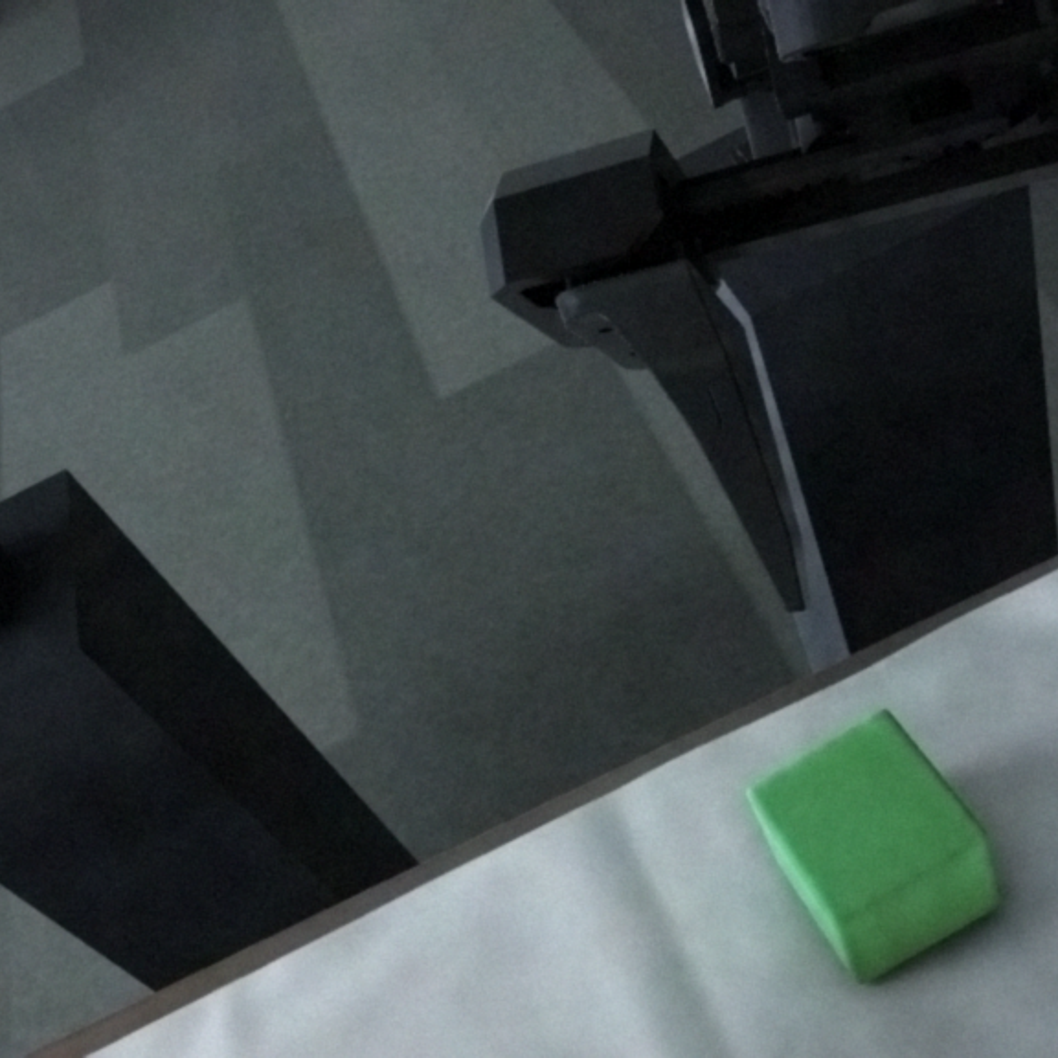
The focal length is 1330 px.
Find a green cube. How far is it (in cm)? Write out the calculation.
Location: (902, 880)
Edge pixels: (822, 744), (937, 942)
Apparent span = √((937 − 822)² + (942 − 744)²) = 229 px
Physical span ≈ 8.1 cm
Distance = focal length × physical span / apparent span = 1330 × 8.1 / 229 = 47.0 cm
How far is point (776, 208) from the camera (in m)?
0.28
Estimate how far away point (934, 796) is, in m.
0.46
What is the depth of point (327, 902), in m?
0.86
